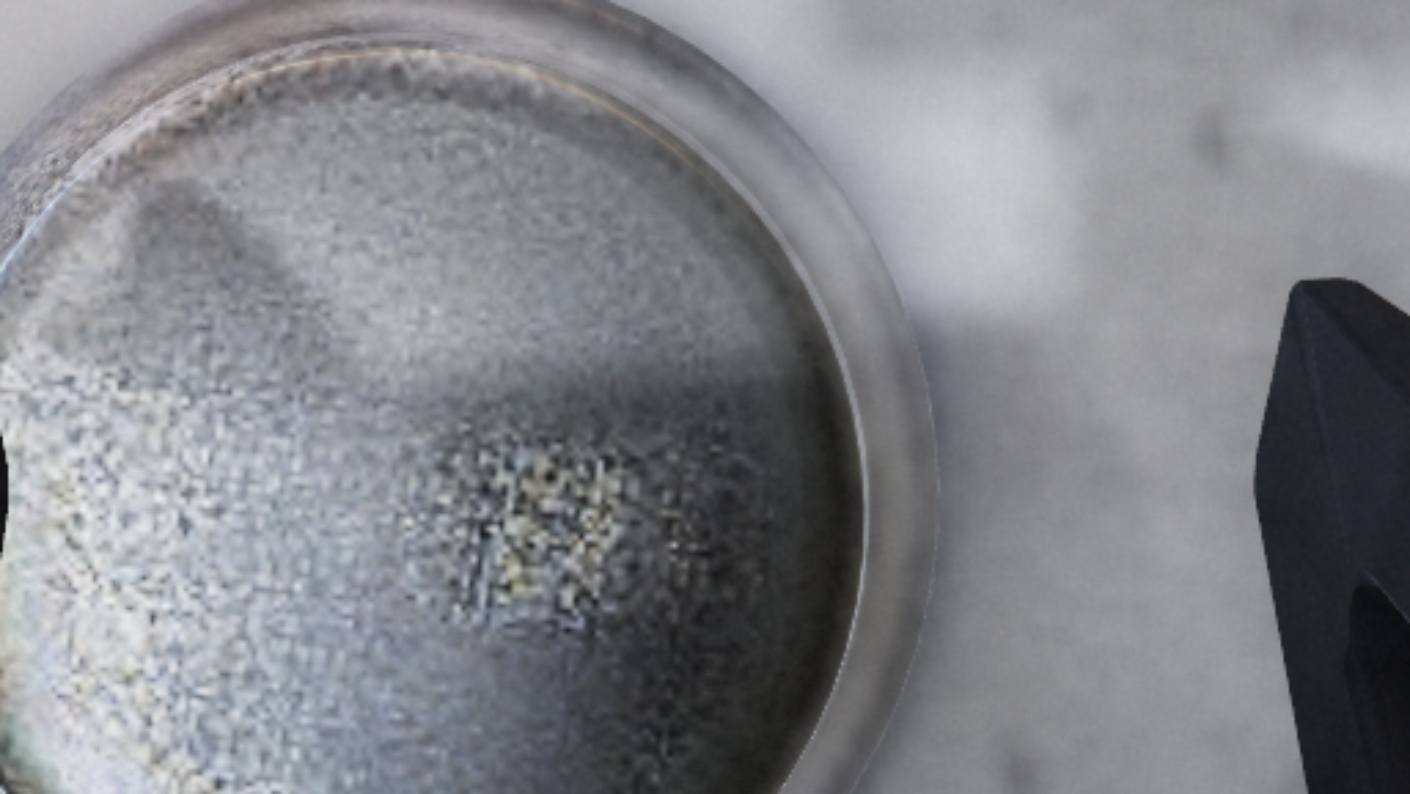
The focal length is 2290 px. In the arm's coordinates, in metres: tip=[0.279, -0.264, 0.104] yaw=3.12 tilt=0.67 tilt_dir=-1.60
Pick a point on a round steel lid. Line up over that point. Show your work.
Round steel lid: pixel (421, 471)
Spot straight below the gripper: (620, 347)
Error right in the image ≈ -0.012 m
Error up in the image ≈ -0.007 m
Image right, in the arm's axes = (cos(yaw), sin(yaw)) = (cos(3.12), sin(3.12)) = (-1.000, 0.022)
Image up, in the arm's axes = (-sin(yaw), cos(yaw)) = (-0.022, -1.000)
Move = error right × image right + error up × image up = -0.012 × (-1.000, 0.022) + (-0.007) × (-0.022, -1.000) = (0.012, 0.007) m
Target = tip + move = (0.279, -0.264) + (0.012, 0.007) = (0.291, -0.257) m
Length of the move = √(0.012² + 0.007²) = 0.014 m
Lined up already (within 0.02 m)? 0.014 < 0.02, so yes
